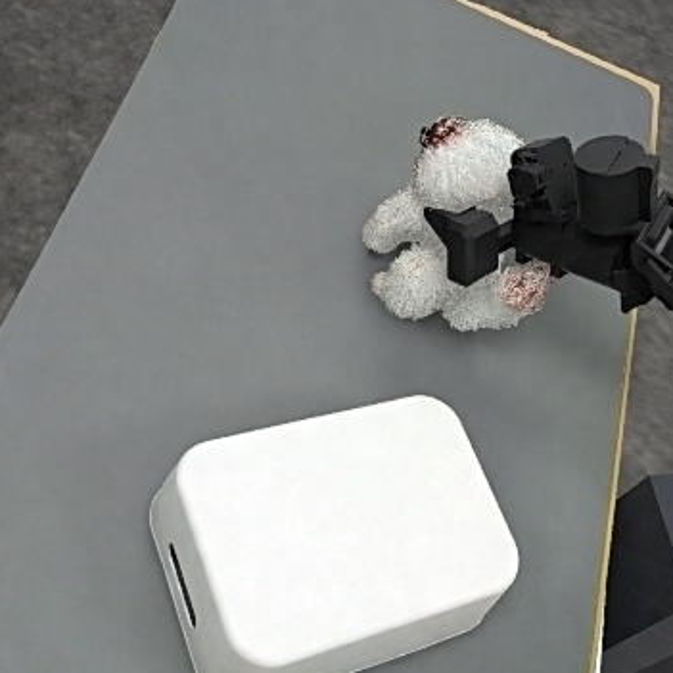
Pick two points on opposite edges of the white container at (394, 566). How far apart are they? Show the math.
Actual size ≈ 21.1 cm
Edges: (297, 422), (372, 664)
Size in pixels = √((372 − 297)² + (664 − 422)²) = 253 px
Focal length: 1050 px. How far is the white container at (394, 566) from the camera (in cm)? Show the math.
Depth = focal length × actual size / size in pixels = 1050 × 21.1 / 253 = 87.6 cm
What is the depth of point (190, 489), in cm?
82.6
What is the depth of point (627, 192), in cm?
84.4
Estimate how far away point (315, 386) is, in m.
1.022
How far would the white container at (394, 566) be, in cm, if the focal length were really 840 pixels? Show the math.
Depth = focal length × actual size / size in pixels = 840 × 21.1 / 253 = 70.1 cm
